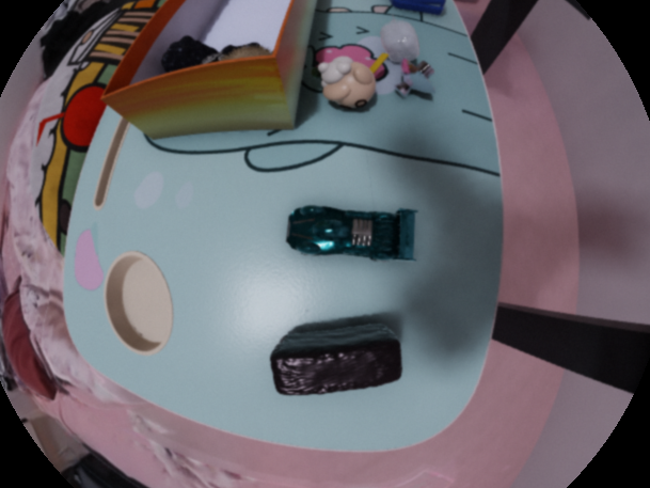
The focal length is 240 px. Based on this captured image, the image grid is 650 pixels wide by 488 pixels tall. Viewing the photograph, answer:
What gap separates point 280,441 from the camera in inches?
5.26

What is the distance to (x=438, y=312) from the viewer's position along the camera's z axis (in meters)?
0.141

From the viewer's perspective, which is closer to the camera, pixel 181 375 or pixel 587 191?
pixel 181 375

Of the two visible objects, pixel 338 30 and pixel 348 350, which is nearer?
pixel 348 350

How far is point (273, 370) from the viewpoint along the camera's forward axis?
0.336 feet

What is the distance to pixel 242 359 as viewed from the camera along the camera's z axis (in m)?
0.140

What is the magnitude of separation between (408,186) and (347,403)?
0.490ft

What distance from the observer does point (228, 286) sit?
0.144 m

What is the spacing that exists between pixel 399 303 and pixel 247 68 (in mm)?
157

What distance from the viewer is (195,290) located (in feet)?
0.473

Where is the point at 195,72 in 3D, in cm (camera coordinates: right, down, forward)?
(-6.5, -8.7, 8.8)

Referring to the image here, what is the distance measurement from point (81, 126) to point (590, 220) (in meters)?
0.919

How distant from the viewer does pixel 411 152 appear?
0.495 feet

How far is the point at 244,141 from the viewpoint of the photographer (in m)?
0.153

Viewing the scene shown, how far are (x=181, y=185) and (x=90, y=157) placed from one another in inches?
6.01

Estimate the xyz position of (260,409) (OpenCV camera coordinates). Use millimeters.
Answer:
(-44, 115, 136)

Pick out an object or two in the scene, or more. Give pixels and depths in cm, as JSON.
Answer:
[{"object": "dark glossy block", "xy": [310, 352], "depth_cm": 10.3}, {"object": "blue tin case", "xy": [430, 11], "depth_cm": 16.0}]

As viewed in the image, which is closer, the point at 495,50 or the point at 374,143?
the point at 374,143
